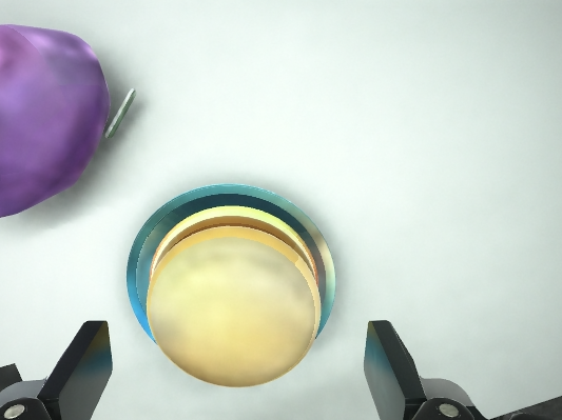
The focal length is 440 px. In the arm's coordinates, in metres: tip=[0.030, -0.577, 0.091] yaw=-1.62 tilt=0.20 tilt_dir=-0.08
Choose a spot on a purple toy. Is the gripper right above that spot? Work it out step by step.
Purple toy: pixel (31, 136)
Going straight down, the gripper lands at: (239, 308)
Offset right in the picture ≈ -0.076 m
Offset up in the picture ≈ 0.067 m
Picture right, in the arm's axes = (cos(yaw), sin(yaw)) = (cos(-1.62), sin(-1.62)) = (-0.049, -0.999)
Picture up, in the arm's axes = (-sin(yaw), cos(yaw)) = (0.999, -0.049)
Move = offset right × picture right + offset up × picture up = -0.076 × (-0.049, -0.999) + 0.067 × (0.999, -0.049) = (0.071, 0.073) m
New position = tip + move = (0.030, -0.577) + (0.071, 0.073) = (0.101, -0.504) m
Distance to move = √(0.071² + 0.073²) = 0.102 m
Lined up (within 0.02 m)? 0.102 ≥ 0.02, so no
